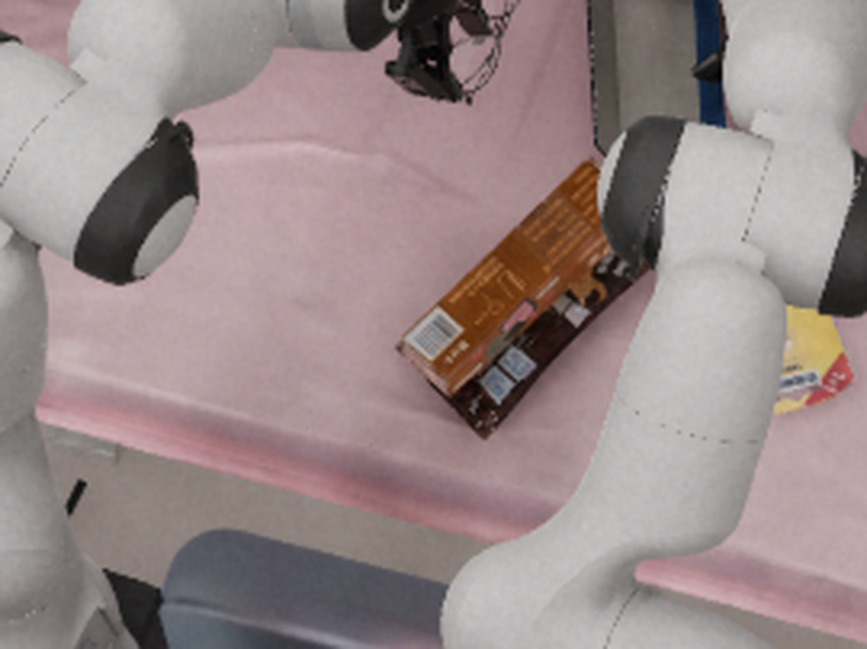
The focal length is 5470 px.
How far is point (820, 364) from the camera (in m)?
4.338
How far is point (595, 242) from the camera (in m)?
4.311
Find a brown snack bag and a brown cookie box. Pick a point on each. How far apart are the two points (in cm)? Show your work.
Brown snack bag: pixel (499, 396), depth ≈ 431.8 cm
Brown cookie box: pixel (563, 252), depth ≈ 429.0 cm
Gap in the image plane ≈ 12.6 cm
Depth gap = 431.8 - 429.0 = 2.8 cm
Distance = sqrt(gap in the image plane^2 + depth gap^2) = sqrt(12.6^2 + 2.8^2) = 12.9 cm
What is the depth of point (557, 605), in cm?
379.7
